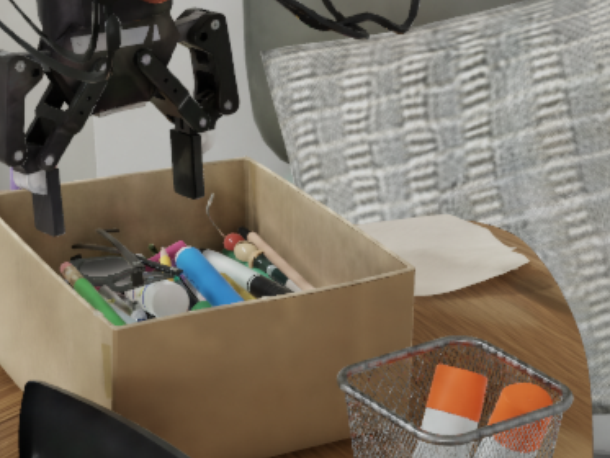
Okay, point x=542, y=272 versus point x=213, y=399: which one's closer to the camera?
Point x=213, y=399.
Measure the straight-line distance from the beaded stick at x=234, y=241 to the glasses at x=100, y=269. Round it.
0.1 m.
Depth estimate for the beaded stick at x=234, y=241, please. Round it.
1.4 m.
